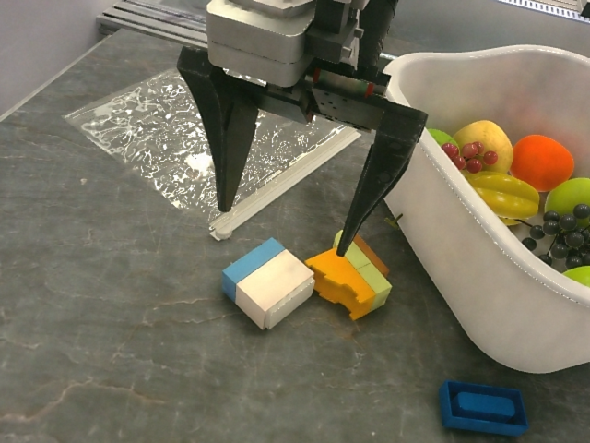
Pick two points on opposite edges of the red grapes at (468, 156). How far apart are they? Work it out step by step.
Physical span ≈ 3.2 cm
Edge pixels: (468, 143), (469, 172)
Span in the image = √((469 - 468)² + (172 - 143)²) = 29 px
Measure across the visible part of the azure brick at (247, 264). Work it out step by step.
Physical span ≈ 7.0 cm
Edge pixels: (223, 291), (273, 238)
Span in the image = √((273 - 223)² + (291 - 238)²) = 73 px
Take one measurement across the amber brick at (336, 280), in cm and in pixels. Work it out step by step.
Physical span ≈ 7.1 cm
Edge pixels: (316, 256), (364, 314)
Span in the image = √((364 - 316)² + (314 - 256)²) = 75 px
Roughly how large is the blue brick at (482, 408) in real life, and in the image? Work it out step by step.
Physical span ≈ 6.8 cm
Edge pixels: (439, 402), (525, 414)
Span in the image = √((525 - 439)² + (414 - 402)²) = 87 px
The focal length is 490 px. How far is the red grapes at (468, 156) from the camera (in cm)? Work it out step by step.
Depth = focal length × physical span / span in the image = 490 × 3.2 / 29 = 54.1 cm
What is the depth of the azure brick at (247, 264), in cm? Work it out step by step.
Depth = focal length × physical span / span in the image = 490 × 7.0 / 73 = 47.0 cm
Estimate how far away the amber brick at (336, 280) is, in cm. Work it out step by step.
Depth = focal length × physical span / span in the image = 490 × 7.1 / 75 = 46.4 cm
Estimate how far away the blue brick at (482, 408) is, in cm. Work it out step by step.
Depth = focal length × physical span / span in the image = 490 × 6.8 / 87 = 38.3 cm
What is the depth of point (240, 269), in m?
0.452
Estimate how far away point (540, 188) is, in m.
0.581
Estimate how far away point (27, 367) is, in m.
0.401
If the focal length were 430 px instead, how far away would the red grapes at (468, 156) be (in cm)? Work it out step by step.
Depth = focal length × physical span / span in the image = 430 × 3.2 / 29 = 47.4 cm
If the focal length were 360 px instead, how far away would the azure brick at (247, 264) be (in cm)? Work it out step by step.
Depth = focal length × physical span / span in the image = 360 × 7.0 / 73 = 34.5 cm
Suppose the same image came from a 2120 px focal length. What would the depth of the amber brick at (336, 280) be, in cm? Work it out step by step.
Depth = focal length × physical span / span in the image = 2120 × 7.1 / 75 = 200.7 cm
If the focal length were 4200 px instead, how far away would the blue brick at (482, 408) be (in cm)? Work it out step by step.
Depth = focal length × physical span / span in the image = 4200 × 6.8 / 87 = 328.3 cm
